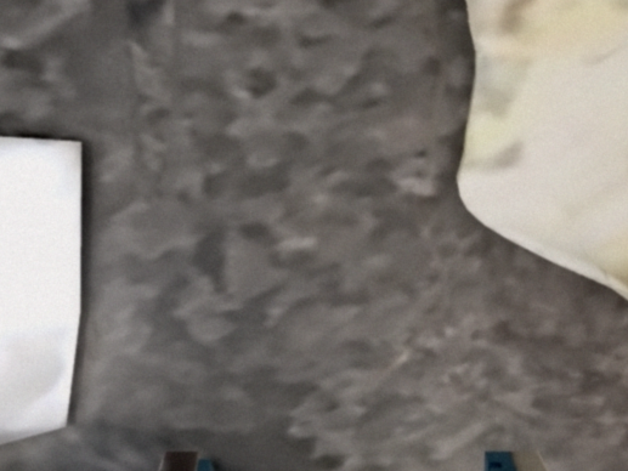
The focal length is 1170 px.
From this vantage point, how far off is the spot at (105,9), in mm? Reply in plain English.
The z-distance from the camera to the spot at (105,9) is 307 mm.
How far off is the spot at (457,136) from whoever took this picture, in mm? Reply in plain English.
The spot at (457,136) appears at a camera distance of 331 mm.
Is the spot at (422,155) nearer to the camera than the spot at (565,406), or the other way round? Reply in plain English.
Between the spot at (565,406) and the spot at (422,155), the one closer to the camera is the spot at (422,155).
